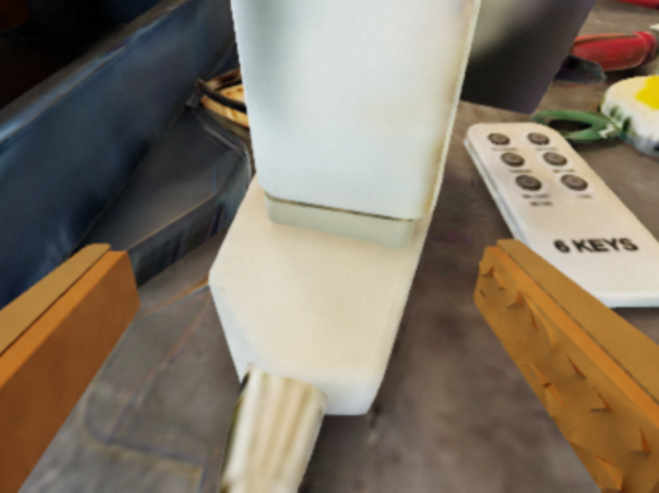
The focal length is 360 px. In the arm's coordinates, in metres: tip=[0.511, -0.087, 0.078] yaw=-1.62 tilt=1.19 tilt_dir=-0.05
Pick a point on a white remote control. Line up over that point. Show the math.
White remote control: pixel (610, 245)
Spot straight below the gripper: (306, 297)
Gap right in the image ≈ 0.086 m
Gap up in the image ≈ 0.025 m
Image right, in the arm's axes = (cos(yaw), sin(yaw)) = (cos(-1.62), sin(-1.62)) = (-0.049, -0.999)
Image up, in the arm's axes = (-sin(yaw), cos(yaw)) = (0.999, -0.049)
Move = gap right × image right + gap up × image up = 0.086 × (-0.049, -0.999) + 0.025 × (0.999, -0.049) = (0.021, -0.087) m
New position = tip + move = (0.511, -0.087) + (0.021, -0.087) = (0.532, -0.174) m
Length of the move = √(0.021² + (-0.087)²) = 0.089 m
Lined up to begin with (within 0.02 m)? 0.089 ≥ 0.02, so no
